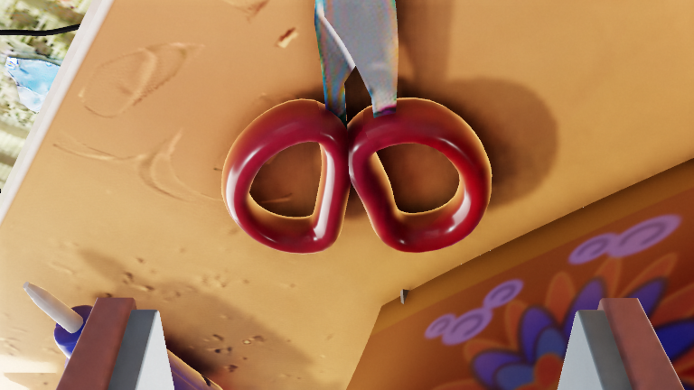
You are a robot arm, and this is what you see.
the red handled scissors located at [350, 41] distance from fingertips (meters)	0.088
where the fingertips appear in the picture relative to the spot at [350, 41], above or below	below
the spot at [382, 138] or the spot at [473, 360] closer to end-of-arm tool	spot at [382, 138]
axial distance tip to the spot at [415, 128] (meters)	0.091
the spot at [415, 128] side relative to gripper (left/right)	right
